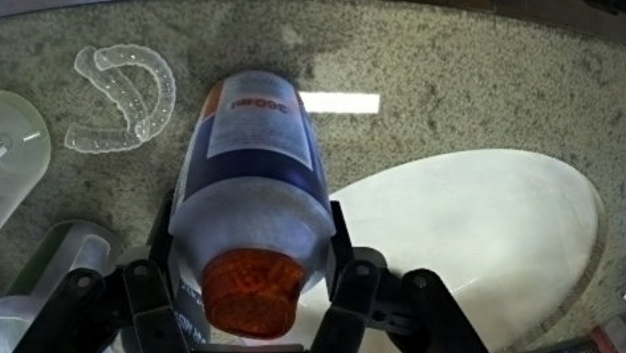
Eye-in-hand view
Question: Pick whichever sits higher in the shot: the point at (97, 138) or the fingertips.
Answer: The point at (97, 138).

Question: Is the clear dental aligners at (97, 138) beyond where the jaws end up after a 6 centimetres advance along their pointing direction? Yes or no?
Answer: Yes.

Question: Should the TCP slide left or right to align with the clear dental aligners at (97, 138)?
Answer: Left.

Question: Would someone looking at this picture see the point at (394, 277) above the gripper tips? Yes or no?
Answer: No.

